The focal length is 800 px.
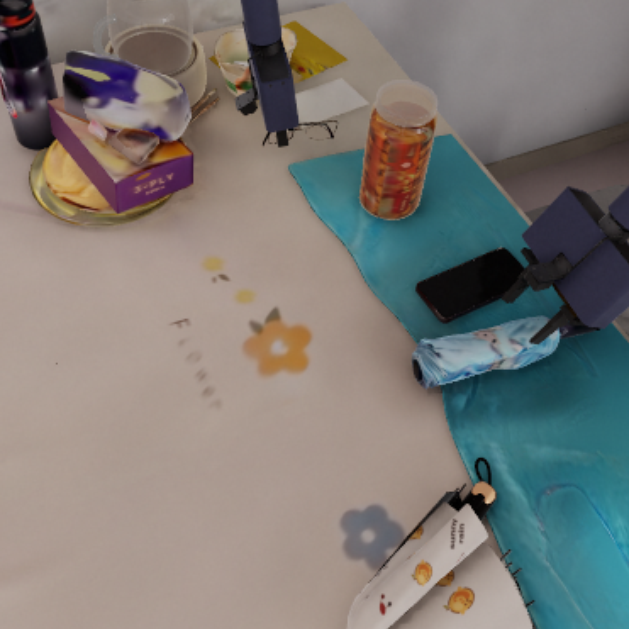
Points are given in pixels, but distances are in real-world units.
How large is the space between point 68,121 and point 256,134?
32.1 cm

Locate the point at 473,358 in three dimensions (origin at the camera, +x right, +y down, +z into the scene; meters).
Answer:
(0.210, 0.058, 1.064)

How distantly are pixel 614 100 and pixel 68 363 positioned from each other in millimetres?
1932

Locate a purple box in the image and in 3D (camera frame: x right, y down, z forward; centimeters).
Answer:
[158,172], at (-23.4, -21.4, 120.0)

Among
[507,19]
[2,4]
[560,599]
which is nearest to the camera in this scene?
[560,599]

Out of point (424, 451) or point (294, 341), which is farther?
point (294, 341)

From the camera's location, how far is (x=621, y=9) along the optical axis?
2090mm

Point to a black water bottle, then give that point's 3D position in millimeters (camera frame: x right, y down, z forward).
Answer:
(14, 48), at (-442, -392, 1169)

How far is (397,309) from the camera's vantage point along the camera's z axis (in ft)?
3.849

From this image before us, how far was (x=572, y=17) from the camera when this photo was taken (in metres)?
2.032

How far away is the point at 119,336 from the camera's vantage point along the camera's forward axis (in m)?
1.121

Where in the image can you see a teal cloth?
(599, 429)

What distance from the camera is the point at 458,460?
1039mm

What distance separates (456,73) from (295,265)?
3.361ft

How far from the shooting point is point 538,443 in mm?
1056

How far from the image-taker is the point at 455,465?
40.71 inches

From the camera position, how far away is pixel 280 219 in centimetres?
127.2

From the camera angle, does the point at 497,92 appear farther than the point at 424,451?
Yes

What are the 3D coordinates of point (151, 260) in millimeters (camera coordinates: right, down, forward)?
(-245, -82, 1206)

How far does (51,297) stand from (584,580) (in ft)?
2.605
